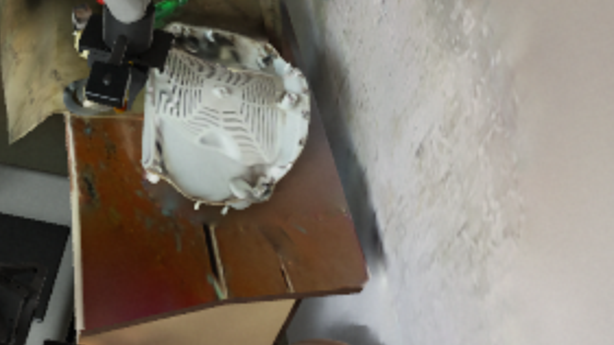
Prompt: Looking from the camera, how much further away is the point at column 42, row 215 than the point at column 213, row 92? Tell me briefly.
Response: That's about 27.1 cm.

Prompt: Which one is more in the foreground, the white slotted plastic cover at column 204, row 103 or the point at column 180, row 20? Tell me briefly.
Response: The white slotted plastic cover at column 204, row 103 is nearer.

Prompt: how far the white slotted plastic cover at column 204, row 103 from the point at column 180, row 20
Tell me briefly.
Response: That's roughly 23.1 cm.

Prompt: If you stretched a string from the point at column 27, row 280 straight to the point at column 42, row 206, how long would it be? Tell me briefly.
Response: Looks like 16.4 cm.

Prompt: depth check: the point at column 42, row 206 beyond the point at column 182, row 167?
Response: yes

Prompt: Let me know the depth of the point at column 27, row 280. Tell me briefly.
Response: It's about 121.6 cm away.

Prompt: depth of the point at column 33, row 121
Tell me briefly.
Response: Maybe 105.6 cm.

